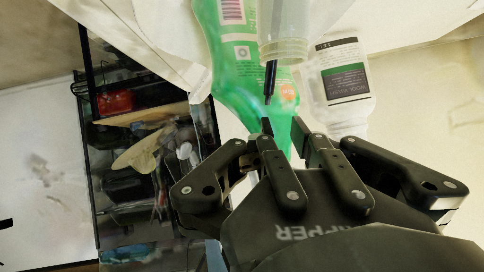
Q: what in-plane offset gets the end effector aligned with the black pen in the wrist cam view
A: Left 0.2 inches, up 0.9 inches.
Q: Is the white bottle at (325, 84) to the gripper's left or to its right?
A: Right.
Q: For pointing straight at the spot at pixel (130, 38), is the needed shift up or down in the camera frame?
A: Up.
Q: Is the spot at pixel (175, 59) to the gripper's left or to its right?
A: Left.
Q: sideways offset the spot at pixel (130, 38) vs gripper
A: Left 7.3 inches.
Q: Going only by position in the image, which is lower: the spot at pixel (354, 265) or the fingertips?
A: The spot at pixel (354, 265).
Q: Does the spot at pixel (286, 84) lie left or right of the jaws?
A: Right.
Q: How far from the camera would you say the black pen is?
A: 7.2 inches.
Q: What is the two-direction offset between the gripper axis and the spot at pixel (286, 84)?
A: Right 0.7 inches, up 0.9 inches.
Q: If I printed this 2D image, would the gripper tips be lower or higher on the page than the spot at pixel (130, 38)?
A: Lower.
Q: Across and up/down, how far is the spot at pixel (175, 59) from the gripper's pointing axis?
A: Left 5.9 inches, up 1.3 inches.
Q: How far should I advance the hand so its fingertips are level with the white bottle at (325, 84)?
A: 7.9 inches.
